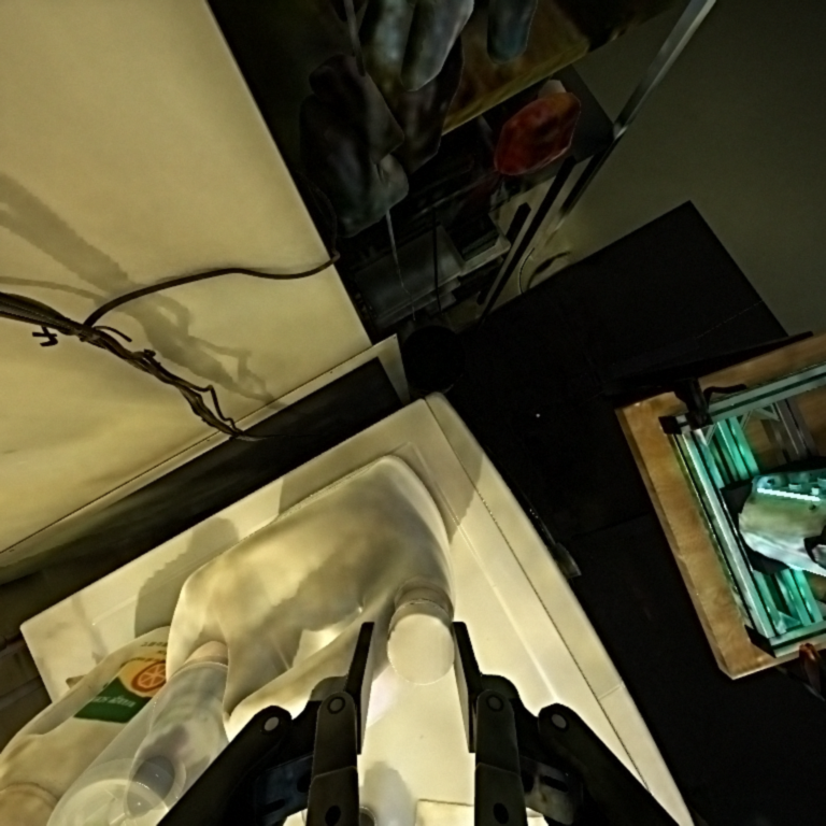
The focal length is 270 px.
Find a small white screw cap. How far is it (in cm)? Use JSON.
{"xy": [423, 639], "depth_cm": 13.0}
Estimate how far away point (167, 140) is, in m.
0.11
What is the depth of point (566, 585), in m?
0.37
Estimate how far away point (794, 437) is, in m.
0.56
